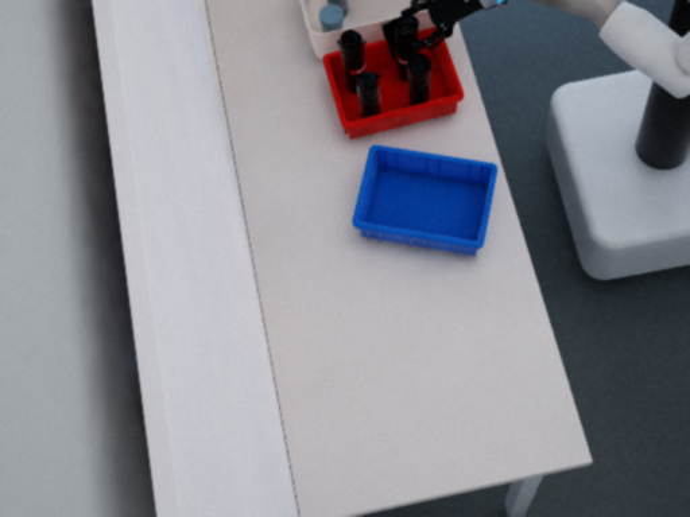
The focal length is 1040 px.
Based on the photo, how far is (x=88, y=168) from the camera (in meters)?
0.968

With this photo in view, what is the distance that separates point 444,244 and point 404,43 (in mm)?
395

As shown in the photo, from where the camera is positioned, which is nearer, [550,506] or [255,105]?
[255,105]

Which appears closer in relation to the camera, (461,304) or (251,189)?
(461,304)

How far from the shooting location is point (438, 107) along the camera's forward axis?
2.016 meters

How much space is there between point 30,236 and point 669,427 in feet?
6.917

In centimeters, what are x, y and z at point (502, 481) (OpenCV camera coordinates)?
(26.7, 37.9, 177.4)

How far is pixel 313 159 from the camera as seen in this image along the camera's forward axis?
2055 millimetres

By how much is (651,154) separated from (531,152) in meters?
0.444

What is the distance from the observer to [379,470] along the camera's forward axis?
1.796m

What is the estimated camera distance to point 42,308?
719 millimetres

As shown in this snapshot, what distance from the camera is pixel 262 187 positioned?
203.8 cm

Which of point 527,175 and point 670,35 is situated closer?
point 670,35

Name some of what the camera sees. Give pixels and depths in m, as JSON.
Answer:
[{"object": "blue box", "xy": [434, 217], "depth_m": 1.980}]

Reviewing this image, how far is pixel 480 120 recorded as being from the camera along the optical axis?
2064mm

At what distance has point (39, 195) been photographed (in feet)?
2.545

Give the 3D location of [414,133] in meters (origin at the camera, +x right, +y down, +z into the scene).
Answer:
(0.137, -0.246, 2.062)

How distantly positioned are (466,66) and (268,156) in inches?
17.46
